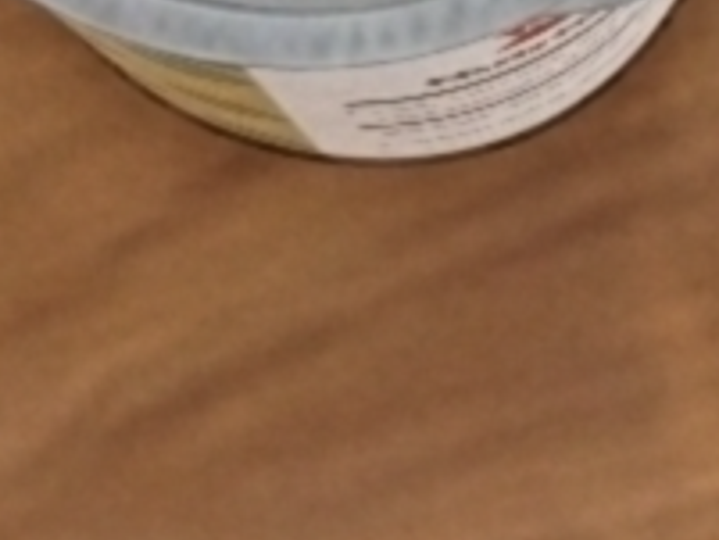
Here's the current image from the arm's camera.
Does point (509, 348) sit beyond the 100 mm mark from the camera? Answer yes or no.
yes
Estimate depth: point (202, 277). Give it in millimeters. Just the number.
191
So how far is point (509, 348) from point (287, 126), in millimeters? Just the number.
32
